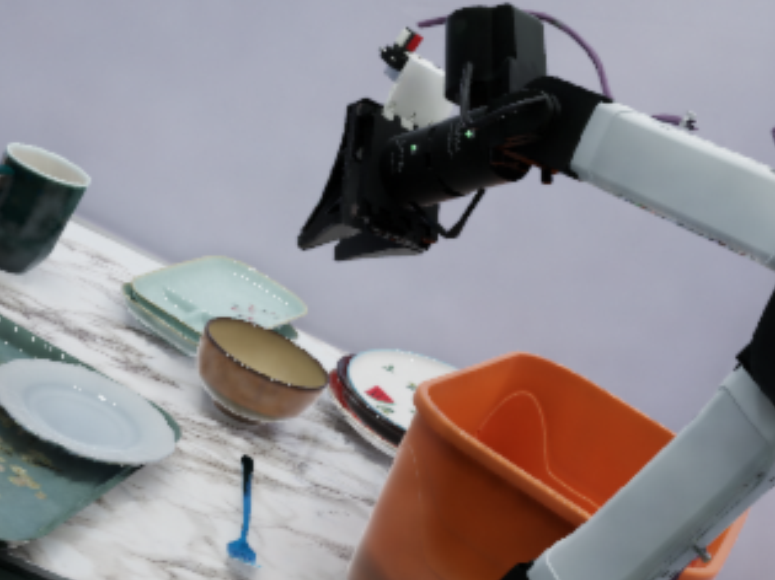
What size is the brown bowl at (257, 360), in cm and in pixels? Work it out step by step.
True span ~ 12.0 cm
Edge pixels: (196, 346), (311, 404)
Span in the image = sqrt((311 - 196)**2 + (404 - 346)**2) = 129 px
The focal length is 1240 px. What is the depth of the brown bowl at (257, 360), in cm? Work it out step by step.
Depth = focal length * true span / span in the image = 1240 * 12.0 / 129 = 115.3 cm
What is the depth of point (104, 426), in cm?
100.3
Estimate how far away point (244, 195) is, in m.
1.50
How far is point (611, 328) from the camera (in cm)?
157.1
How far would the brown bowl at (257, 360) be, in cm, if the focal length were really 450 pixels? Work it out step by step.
Depth = focal length * true span / span in the image = 450 * 12.0 / 129 = 41.9 cm
